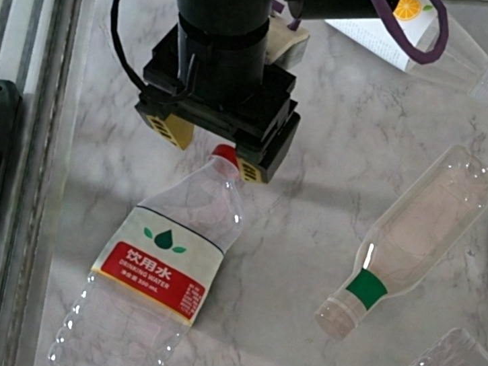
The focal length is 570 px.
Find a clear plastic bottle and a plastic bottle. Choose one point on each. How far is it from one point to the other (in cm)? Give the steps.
Clear plastic bottle: pixel (386, 249), depth ≈ 42.9 cm
Plastic bottle: pixel (191, 233), depth ≈ 43.8 cm
Offset in the image plane ≈ 14.9 cm
Depth offset = 43.8 − 42.9 = 0.9 cm
Distance = √(offset in the image plane² + depth offset²) = √(14.9² + 0.9²) = 14.9 cm
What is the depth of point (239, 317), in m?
0.458
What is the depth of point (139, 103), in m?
0.416
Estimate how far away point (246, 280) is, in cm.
47.0
